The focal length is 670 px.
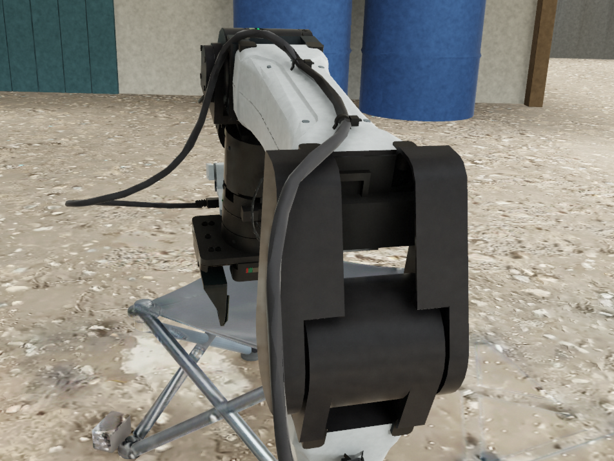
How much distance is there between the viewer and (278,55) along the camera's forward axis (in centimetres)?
43.9

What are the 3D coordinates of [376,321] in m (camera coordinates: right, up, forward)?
(0.032, -0.042, 0.307)

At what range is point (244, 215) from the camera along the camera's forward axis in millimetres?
542

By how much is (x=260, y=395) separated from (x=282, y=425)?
478 millimetres

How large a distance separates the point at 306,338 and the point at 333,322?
0.014 m

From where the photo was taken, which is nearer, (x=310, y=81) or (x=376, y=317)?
(x=376, y=317)

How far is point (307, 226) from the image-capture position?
29.0 cm

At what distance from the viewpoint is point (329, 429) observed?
0.334m

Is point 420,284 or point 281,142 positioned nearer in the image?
point 420,284

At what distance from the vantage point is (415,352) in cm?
30.9

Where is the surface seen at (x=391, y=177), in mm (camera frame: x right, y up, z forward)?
(41, 26, 326)

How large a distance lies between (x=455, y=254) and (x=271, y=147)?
0.140 metres

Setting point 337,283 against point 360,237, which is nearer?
point 337,283

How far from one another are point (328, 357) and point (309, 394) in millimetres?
20

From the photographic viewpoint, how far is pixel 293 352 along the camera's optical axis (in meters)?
0.294

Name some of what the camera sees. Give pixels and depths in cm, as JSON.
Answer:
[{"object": "folding camp stool", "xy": [195, 314], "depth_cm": 78.9}]

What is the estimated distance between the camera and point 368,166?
32.0 cm

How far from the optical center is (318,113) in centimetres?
35.5
